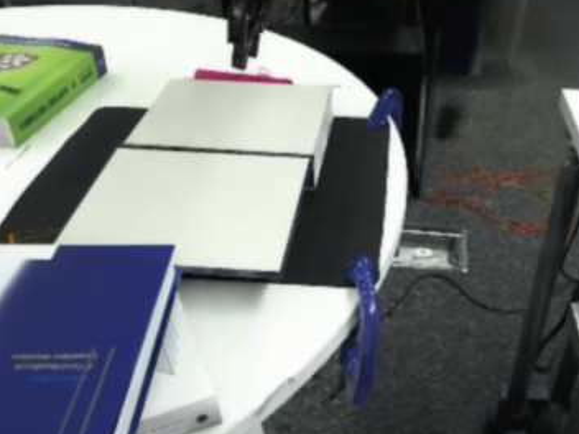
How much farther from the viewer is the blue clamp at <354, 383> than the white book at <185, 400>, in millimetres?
169 mm.
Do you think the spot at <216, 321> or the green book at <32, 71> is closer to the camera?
The spot at <216, 321>.
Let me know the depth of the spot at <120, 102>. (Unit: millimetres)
1037 mm.
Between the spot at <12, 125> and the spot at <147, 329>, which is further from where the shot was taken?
The spot at <12, 125>.
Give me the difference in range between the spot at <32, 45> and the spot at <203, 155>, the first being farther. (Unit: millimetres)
312 mm.
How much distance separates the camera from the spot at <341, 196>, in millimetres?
800 mm.
